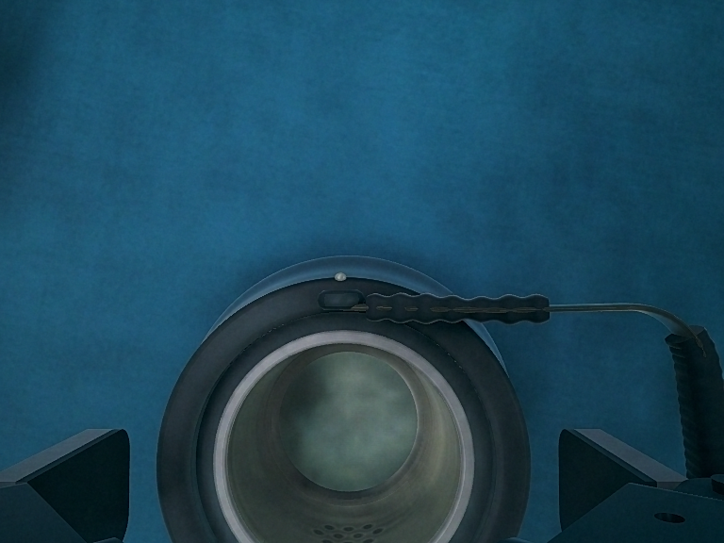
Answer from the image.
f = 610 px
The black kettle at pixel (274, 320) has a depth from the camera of 13.0 centimetres.
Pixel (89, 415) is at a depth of 18.8 centimetres.
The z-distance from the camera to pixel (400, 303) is 12.3 centimetres.
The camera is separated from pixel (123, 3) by 19.4 centimetres.
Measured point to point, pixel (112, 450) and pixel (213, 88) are 12.1 centimetres apart.
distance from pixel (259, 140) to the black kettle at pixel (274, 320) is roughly 8.2 centimetres
